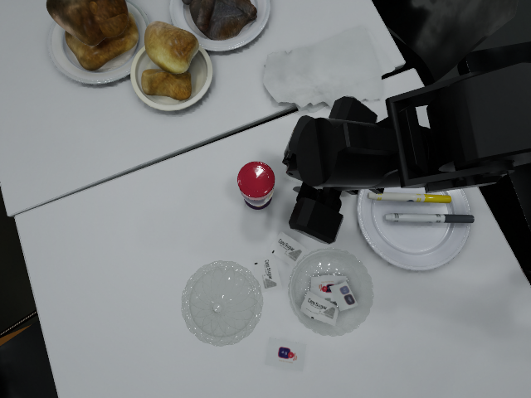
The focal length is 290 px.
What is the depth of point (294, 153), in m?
0.317
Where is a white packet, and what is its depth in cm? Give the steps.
Location: (319, 289)
Edge pixels: (327, 300), (328, 275)
Size in pixels = sqrt((328 - 327)^2 + (300 - 275)^2) = 25 px
Actual size: about 3.9 cm
Distance = focal length * actual size / size in pixels = 290 * 3.9 / 25 = 45.2 cm
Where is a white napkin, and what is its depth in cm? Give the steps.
Location: (338, 67)
Edge pixels: (268, 92), (387, 57)
Size in pixels = sqrt((387 - 268)^2 + (92 - 57)^2) = 124 px
Actual size: about 23.4 cm
Distance = focal length * actual size / size in pixels = 290 * 23.4 / 124 = 54.7 cm
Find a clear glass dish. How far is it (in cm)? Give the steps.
Location: (211, 299)
Edge pixels: (219, 346), (225, 261)
Size in pixels = sqrt((225 - 219)^2 + (346 - 261)^2) = 85 px
Actual size: about 12.8 cm
Distance = focal length * actual size / size in pixels = 290 * 12.8 / 85 = 43.7 cm
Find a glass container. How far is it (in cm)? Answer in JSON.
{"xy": [324, 264], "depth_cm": 47.5}
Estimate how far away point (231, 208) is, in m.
0.498
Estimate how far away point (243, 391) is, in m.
0.448
